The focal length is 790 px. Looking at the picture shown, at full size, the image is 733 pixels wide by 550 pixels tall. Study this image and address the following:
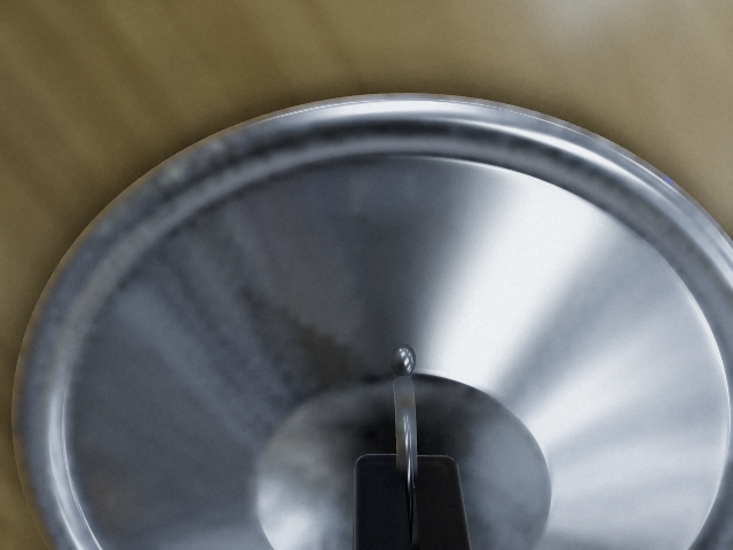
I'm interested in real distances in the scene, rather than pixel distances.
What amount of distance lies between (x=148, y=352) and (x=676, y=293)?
77 mm

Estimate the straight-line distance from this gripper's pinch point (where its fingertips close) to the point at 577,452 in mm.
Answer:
27

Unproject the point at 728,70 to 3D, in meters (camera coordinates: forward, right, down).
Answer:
(0.110, 0.050, -0.028)

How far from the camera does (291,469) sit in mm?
122

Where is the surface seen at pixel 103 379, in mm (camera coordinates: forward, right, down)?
(120, -40, 16)

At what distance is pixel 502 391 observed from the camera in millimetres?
113

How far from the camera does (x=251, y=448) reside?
0.118 meters

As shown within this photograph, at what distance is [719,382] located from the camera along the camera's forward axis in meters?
0.121

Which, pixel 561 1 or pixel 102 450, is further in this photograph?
pixel 102 450

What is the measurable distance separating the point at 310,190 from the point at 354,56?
19mm

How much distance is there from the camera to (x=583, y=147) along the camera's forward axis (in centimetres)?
10.3

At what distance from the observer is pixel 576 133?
102 mm

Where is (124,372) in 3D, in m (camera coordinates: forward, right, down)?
(0.119, -0.036, 0.015)

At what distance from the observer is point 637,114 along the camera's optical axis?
0.112m

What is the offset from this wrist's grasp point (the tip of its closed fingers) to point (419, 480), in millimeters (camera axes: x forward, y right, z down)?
(-11, 2, -6)

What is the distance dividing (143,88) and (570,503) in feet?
0.290

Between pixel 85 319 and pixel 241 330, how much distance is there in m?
0.023

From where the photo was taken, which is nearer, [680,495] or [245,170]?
[245,170]

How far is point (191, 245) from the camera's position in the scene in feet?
0.365

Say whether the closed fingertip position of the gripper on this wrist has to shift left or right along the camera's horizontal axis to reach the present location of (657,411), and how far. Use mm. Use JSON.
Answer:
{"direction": "right", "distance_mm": 38}

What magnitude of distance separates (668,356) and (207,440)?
70 mm

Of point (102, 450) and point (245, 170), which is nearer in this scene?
point (245, 170)

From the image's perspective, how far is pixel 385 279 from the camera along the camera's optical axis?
4.31 inches

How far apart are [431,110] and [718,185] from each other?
4.7cm
